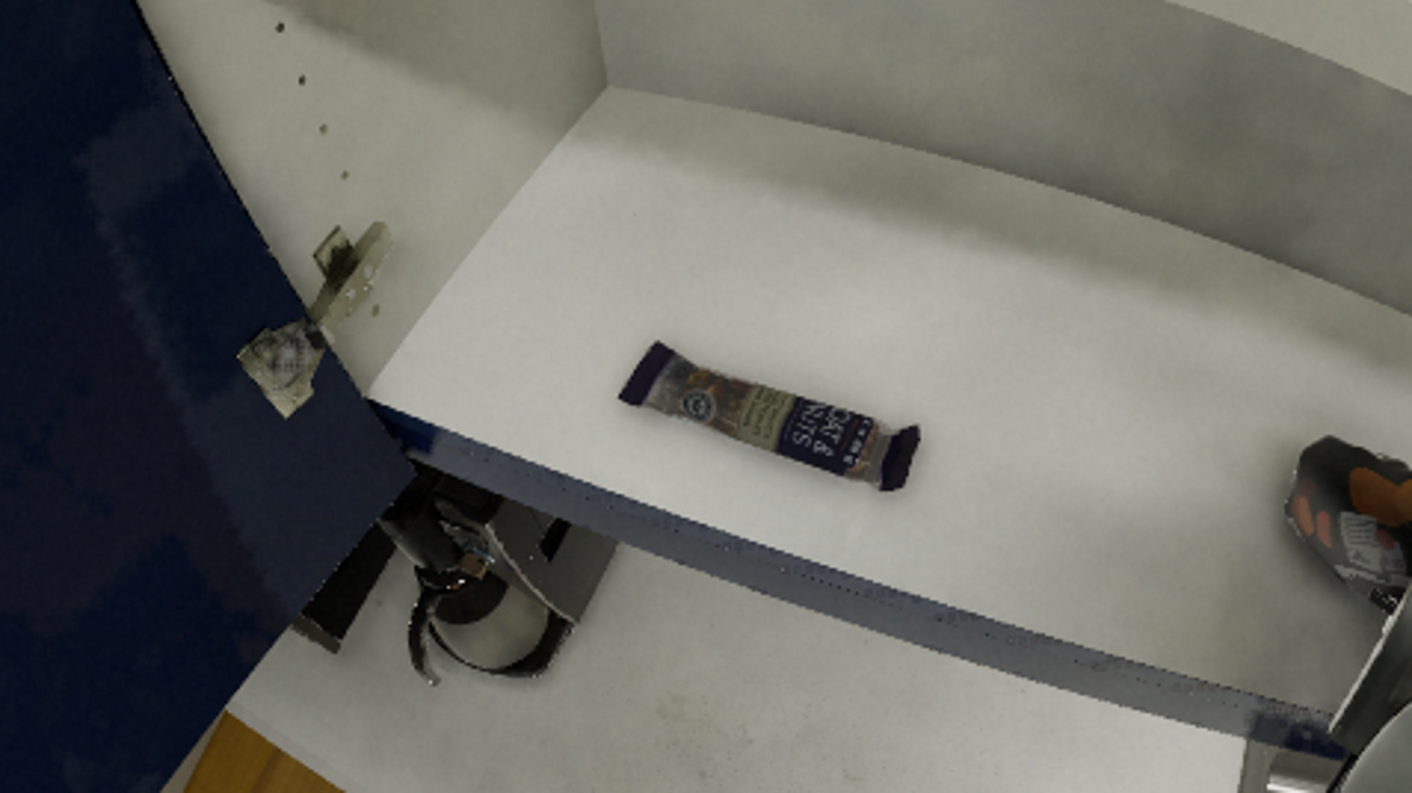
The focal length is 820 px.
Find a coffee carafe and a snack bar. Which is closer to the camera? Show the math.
Coffee carafe: at (510, 622), depth: about 93.9 cm
Snack bar: at (661, 371), depth: about 45.4 cm
Comparison: 45.4 < 93.9
Closer to the camera: snack bar
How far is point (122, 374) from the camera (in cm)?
29.2
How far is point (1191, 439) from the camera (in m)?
0.43
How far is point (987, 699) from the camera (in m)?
0.97
